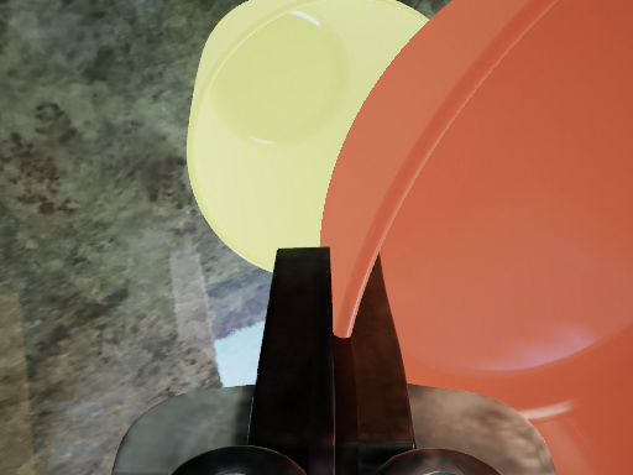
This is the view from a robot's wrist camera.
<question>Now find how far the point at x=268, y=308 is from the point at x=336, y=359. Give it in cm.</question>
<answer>1.2 cm</answer>
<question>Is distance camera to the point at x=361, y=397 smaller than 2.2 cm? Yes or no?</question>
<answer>No</answer>
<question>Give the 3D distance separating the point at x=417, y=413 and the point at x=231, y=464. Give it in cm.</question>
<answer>2.0 cm</answer>
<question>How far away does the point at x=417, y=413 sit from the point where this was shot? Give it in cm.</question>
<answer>5.7 cm</answer>
